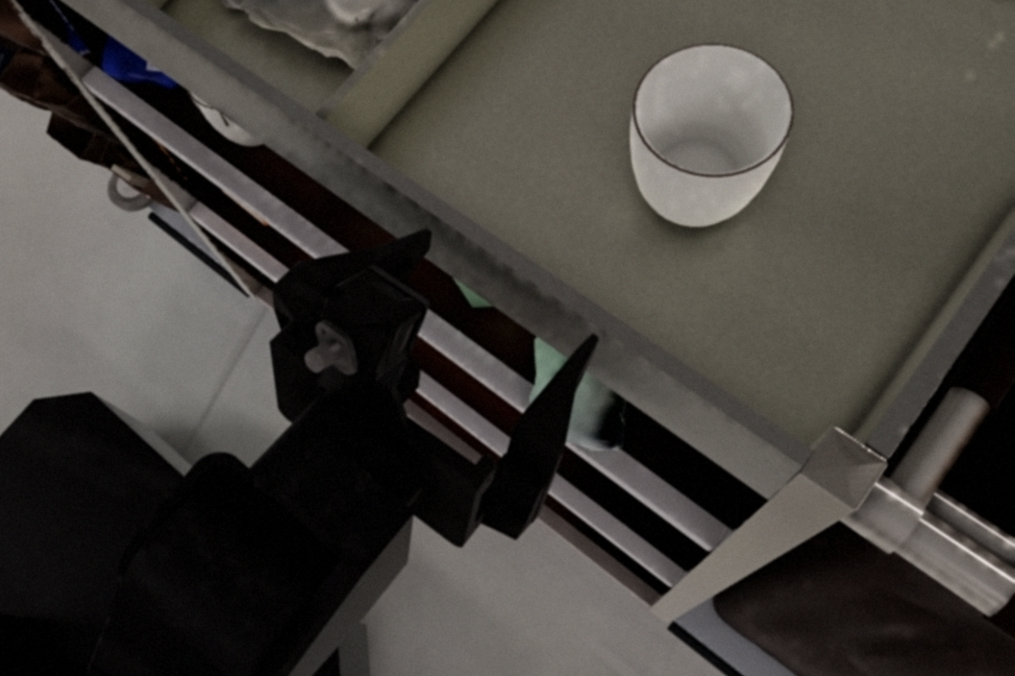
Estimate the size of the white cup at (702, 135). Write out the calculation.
Real size ≈ 9.7 cm
Opposite edges: (667, 218), (740, 48)
Apparent size = √((740 - 667)² + (218 - 48)²) = 185 px
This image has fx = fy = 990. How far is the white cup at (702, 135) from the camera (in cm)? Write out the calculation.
Distance from the camera = focal length · real size / apparent size = 990 · 9.7 / 185 = 51.9 cm
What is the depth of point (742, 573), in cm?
69.3
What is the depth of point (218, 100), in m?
0.625
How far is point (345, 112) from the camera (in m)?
0.572
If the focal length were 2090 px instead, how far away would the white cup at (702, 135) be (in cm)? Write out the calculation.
Distance from the camera = focal length · real size / apparent size = 2090 · 9.7 / 185 = 109.6 cm
